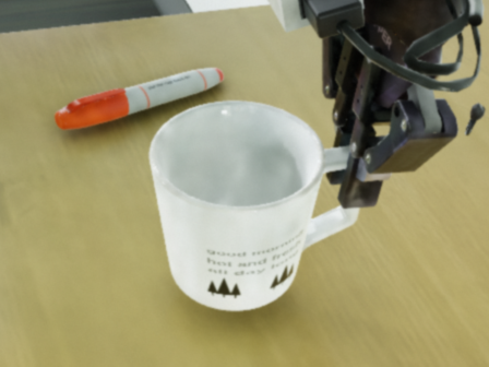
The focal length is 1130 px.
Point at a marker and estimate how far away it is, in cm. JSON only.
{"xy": [183, 83], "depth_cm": 82.8}
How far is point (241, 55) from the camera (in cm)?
89.2
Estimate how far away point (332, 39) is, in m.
0.641
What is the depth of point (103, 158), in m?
0.771
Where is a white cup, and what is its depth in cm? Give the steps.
Position in the image: (218, 180)
Edges: (239, 100), (277, 298)
Size in the image = √((277 − 239)² + (298 − 100)²) = 202 px
Physical size ≈ 11.4 cm
Distance = focal length × physical size / size in the image = 1130 × 11.4 / 202 = 63.8 cm
